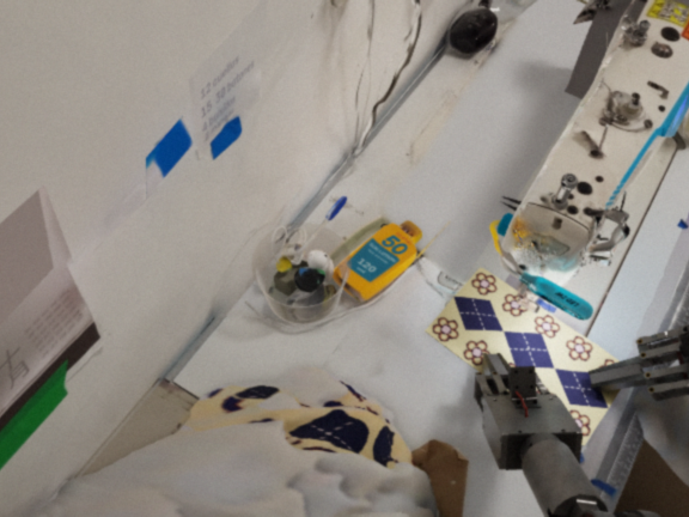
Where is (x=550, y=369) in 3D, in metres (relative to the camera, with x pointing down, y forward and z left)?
(0.141, 0.895, -0.263)

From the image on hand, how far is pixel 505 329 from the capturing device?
921 mm

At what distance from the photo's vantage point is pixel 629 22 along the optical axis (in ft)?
3.07

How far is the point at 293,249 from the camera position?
3.022 feet

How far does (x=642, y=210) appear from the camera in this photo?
1036 mm

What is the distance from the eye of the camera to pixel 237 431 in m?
0.82

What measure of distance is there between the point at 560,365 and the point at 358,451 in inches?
11.34

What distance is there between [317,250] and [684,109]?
513 millimetres

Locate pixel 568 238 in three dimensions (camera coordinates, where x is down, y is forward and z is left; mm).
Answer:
(-21, 763, -244)

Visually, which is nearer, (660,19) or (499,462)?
(499,462)

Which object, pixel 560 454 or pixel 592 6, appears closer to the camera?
pixel 560 454

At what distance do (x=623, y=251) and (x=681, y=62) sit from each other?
0.872 ft

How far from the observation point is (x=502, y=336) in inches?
36.06

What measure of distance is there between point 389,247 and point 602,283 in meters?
0.30

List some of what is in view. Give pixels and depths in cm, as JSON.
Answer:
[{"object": "teal lamp", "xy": [541, 289], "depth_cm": 80.4}, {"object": "yellow sunscreen bottle", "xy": [366, 260], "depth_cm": 95.5}, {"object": "black oval disc", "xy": [468, 42], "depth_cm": 118.0}]

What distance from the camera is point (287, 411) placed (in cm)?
82.9

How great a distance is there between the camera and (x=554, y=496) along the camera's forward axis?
592 millimetres

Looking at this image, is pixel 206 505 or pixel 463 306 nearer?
pixel 206 505
